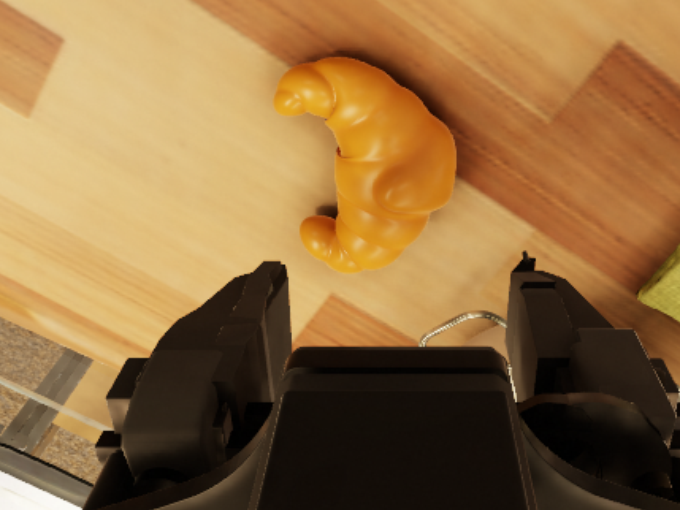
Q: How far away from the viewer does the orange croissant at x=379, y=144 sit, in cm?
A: 17.6
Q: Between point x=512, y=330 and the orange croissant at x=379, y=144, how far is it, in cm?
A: 6.2
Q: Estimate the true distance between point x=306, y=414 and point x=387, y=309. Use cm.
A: 15.8
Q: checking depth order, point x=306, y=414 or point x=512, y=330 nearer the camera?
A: point x=306, y=414
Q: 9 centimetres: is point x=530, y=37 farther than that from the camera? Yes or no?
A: Yes.
